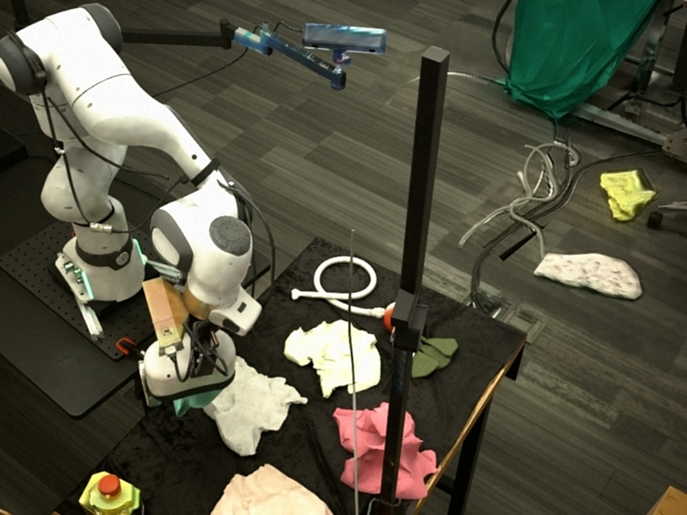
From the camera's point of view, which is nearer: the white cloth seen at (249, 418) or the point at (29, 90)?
point at (29, 90)
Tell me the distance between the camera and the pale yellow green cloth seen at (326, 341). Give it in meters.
1.93
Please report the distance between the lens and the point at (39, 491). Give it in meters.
2.63
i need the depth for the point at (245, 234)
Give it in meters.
1.32
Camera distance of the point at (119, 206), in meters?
1.81
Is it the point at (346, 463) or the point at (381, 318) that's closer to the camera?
point at (346, 463)
